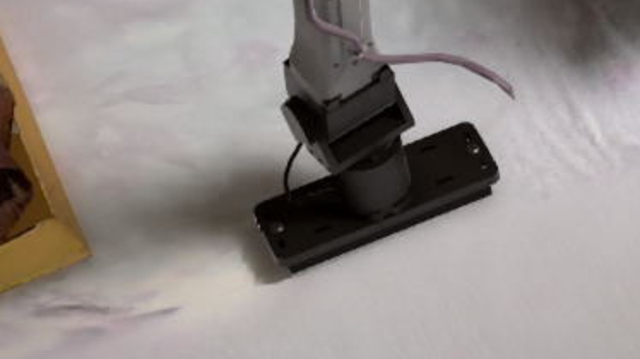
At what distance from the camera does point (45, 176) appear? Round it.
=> 2.5 m.
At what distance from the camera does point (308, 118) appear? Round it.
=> 2.4 m.
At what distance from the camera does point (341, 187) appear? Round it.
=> 2.4 m.
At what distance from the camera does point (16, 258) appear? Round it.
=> 2.5 m.
